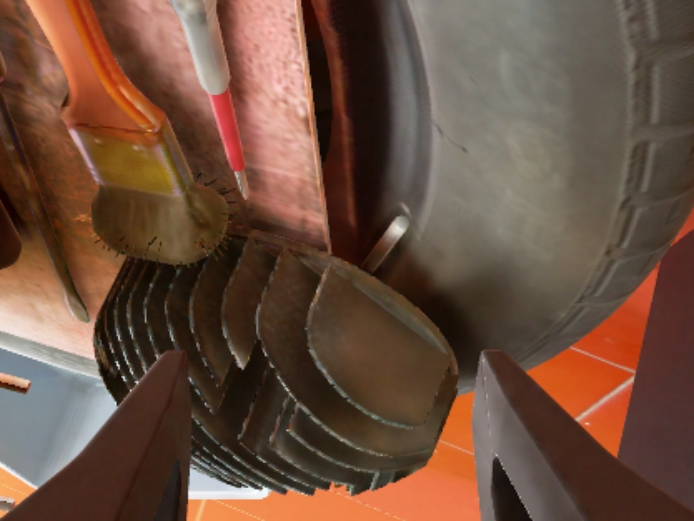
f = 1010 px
depth to the thin rounded rod at 400,222 = 35.4 centimeters
depth at the paint brush at 132,132 = 28.1 centimeters
the spot at pixel 150,178 distance from viewpoint = 29.6 centimeters
camera-to-spot at pixel 348,365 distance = 32.8 centimeters
the spot at pixel 658,64/the spot at pixel 421,277 farther from lens = The spot at pixel 421,277
the spot at pixel 426,325 z distance from camera = 34.6 centimeters
